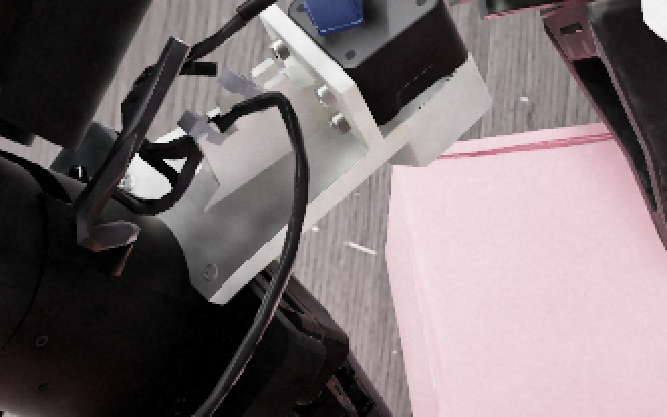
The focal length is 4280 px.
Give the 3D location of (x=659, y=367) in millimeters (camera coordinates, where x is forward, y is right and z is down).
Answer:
(1169, 89, 44)

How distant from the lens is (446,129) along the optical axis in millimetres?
1067

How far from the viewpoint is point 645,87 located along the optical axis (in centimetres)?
116.8

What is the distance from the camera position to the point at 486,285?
3.921ft

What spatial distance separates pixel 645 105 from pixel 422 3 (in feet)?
0.47

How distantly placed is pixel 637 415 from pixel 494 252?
7.5 centimetres

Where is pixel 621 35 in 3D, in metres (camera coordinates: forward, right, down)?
(1.161, 0.078, -0.047)

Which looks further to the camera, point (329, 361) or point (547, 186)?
point (547, 186)

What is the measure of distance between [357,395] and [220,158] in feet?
0.34

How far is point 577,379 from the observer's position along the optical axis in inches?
45.95

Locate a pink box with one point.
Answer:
(577,353)

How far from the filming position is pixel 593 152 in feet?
4.05

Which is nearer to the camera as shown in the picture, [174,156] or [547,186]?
[174,156]

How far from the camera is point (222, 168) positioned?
1.05 m

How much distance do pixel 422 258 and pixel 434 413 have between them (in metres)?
0.06

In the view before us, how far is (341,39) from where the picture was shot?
3.427 feet

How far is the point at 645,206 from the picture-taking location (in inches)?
47.85
